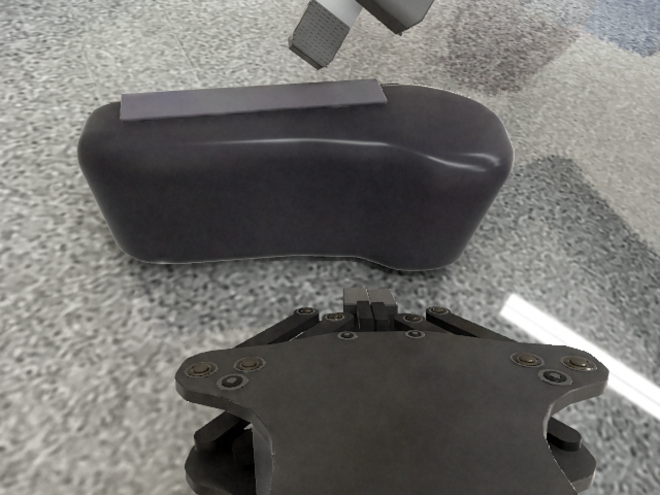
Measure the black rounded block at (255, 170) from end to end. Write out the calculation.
Real span ≈ 15.6 cm
Edge pixels: (79, 165), (508, 178)
Apparent span = √((508 − 79)² + (178 − 165)²) = 429 px
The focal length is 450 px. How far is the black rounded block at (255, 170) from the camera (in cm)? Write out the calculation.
Depth = focal length × real span / apparent span = 450 × 15.6 / 429 = 16.4 cm
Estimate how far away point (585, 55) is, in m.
0.38
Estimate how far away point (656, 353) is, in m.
0.22
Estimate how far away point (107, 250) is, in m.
0.22
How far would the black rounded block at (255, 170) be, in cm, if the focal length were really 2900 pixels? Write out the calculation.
Depth = focal length × real span / apparent span = 2900 × 15.6 / 429 = 105.5 cm
